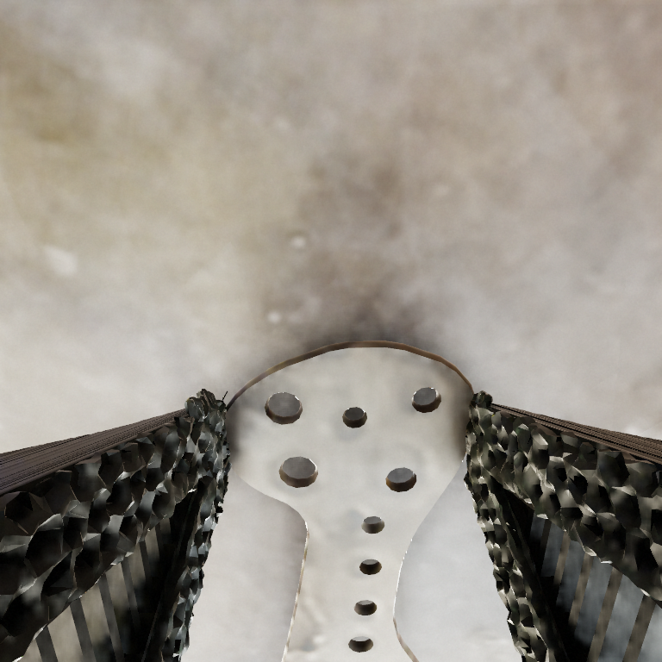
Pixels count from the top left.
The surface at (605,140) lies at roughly 87 mm from the camera.
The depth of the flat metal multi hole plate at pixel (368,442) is 95 mm.
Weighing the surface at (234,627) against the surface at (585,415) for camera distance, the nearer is the surface at (585,415).
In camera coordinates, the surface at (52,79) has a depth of 83 mm.
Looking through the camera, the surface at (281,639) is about 155 mm away.
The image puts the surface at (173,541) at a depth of 74 mm.
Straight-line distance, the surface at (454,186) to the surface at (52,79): 82 mm.
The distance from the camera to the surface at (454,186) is 91 mm.
